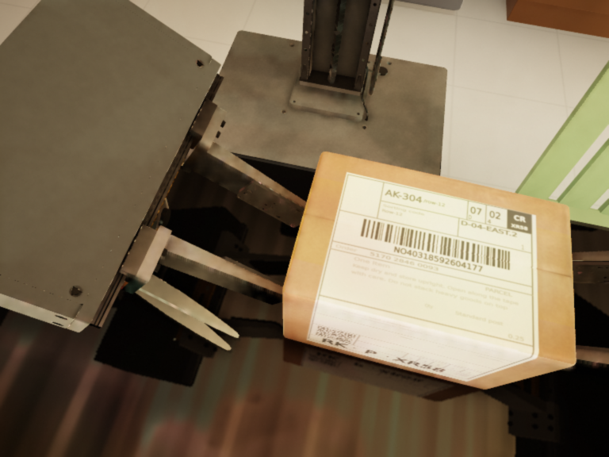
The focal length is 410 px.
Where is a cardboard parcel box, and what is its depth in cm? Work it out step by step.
Location: (345, 289)
Endpoints: (295, 243), (573, 308)
Span in the image = √((573 - 295)² + (308 - 243)²) = 285 px
Physical span ≈ 13.4 cm
Depth = focal length · physical span / span in the image = 410 · 13.4 / 285 = 19.3 cm
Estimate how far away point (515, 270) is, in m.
0.20
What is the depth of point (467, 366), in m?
0.22
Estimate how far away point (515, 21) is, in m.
1.64
